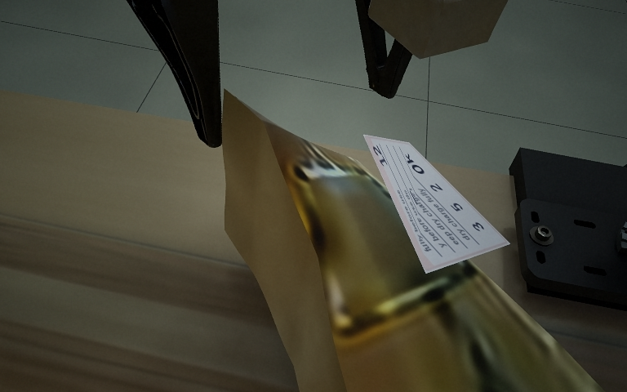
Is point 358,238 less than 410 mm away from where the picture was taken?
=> Yes
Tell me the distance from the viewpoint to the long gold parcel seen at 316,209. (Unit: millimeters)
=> 243 mm
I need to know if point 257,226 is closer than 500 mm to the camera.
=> Yes
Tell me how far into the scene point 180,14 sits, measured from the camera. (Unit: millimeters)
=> 192 mm
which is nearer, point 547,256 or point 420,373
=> Point 420,373
